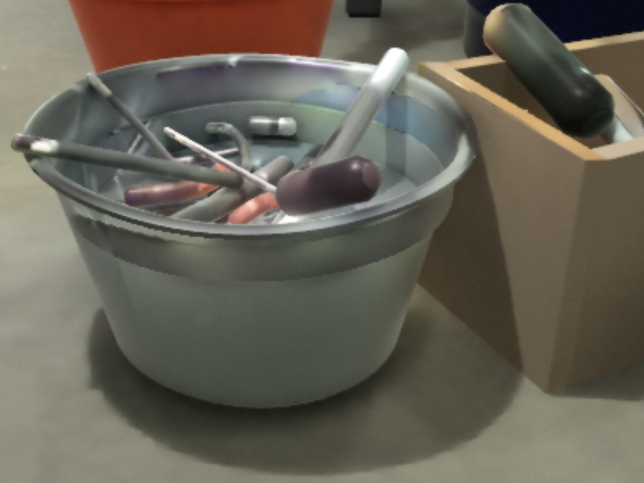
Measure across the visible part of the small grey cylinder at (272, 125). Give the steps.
True size: about 3.9 cm
Endpoints: (246, 125), (295, 125)
Size in pixels = 295 - 246 = 49 px
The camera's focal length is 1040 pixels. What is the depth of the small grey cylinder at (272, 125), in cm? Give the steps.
Distance from the camera = focal length * true size / size in pixels = 1040 * 3.9 / 49 = 82.8 cm
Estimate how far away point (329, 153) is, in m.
0.71
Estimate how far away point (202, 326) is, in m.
0.65
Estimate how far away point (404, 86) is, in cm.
78.9
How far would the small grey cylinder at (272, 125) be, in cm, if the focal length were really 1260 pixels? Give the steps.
Distance from the camera = focal length * true size / size in pixels = 1260 * 3.9 / 49 = 100.3 cm
